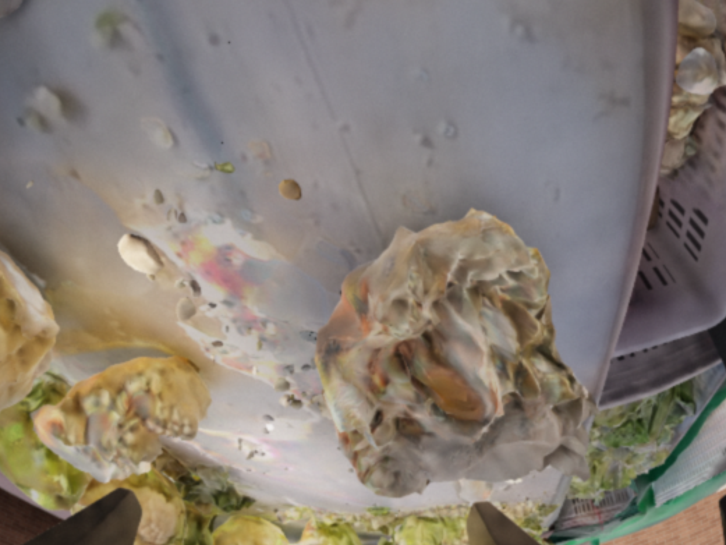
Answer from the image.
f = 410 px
**Question:** TCP to point (677, 120), side/vertical/depth components, in inches? Round it. Answer in JSON. Positive means right and up and forward.
**Answer:** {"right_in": 12, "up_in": 4, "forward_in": 9}

**Question:** How far are the gripper fingertips from point (91, 453), in inches? Round it. Answer in JSON.
**Answer:** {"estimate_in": 8}

**Question:** How far forward is point (52, 428), measured from the fingertips along where the gripper points, in inches? Round it. Answer in JSON.
**Answer:** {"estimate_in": 3}

**Question:** I need to center on point (52, 428). Shift left or right? Answer in JSON.
**Answer:** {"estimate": "left"}

